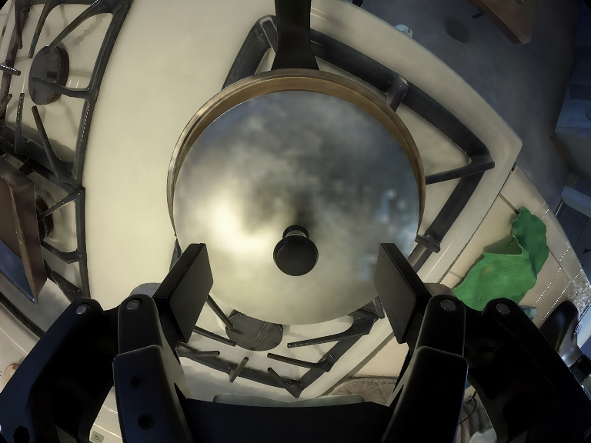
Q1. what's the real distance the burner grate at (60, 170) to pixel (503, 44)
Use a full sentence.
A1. In the real scene, the burner grate at (60, 170) and pixel (503, 44) are separated by 183.1 centimetres, point to point.

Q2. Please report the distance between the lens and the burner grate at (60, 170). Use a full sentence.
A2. The burner grate at (60, 170) sits 19.2 centimetres from the camera.

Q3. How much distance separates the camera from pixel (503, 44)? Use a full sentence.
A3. In this image, the depth of pixel (503, 44) is roughly 80.2 centimetres.

